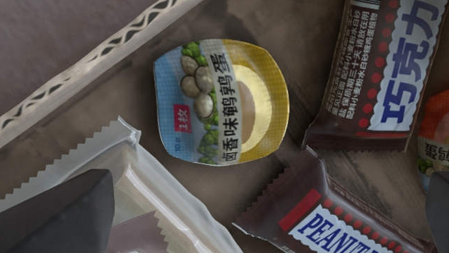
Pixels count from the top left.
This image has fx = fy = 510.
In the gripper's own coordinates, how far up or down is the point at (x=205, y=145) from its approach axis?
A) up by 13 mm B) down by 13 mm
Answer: B
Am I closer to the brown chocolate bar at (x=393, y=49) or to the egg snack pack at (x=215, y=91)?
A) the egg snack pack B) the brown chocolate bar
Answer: A
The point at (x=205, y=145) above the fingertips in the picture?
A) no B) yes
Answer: B
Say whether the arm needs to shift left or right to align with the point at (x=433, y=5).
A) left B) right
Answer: B
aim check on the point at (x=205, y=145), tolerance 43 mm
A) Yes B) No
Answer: A
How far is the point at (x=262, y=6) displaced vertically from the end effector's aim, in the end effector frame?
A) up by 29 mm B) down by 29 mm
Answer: A
